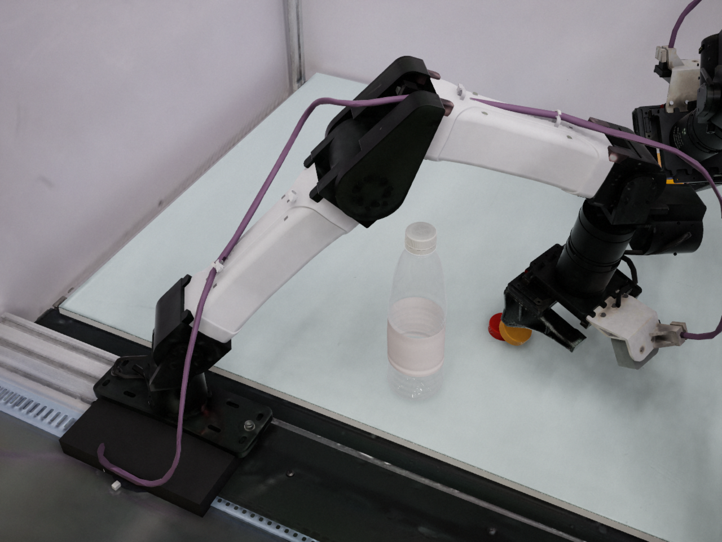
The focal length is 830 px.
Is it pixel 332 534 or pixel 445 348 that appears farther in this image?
pixel 445 348

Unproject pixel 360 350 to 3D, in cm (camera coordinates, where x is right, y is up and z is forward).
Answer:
(-0.1, -9.8, 101.2)

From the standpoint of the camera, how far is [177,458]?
2.516ft

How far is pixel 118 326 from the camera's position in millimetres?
1047

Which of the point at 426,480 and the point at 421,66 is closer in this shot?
the point at 421,66

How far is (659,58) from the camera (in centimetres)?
101.6

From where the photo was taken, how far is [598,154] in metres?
0.742

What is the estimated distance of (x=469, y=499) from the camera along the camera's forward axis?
0.853 m

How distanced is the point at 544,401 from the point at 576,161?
1.056ft

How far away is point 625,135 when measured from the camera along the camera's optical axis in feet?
2.409

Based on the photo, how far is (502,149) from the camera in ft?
2.391

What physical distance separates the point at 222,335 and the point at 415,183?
0.552 meters

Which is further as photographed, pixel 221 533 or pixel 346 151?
pixel 221 533

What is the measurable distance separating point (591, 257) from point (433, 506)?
29.9 centimetres

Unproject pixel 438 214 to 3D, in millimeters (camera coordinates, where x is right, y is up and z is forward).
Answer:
(114, 83, 1220)

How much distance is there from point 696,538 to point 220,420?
500mm

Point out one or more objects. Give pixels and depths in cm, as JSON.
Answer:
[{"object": "clear bottle", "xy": [410, 276], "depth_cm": 83.4}, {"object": "white bottle cap", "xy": [424, 238], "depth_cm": 81.2}]

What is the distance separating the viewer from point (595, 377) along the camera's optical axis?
97.7 centimetres
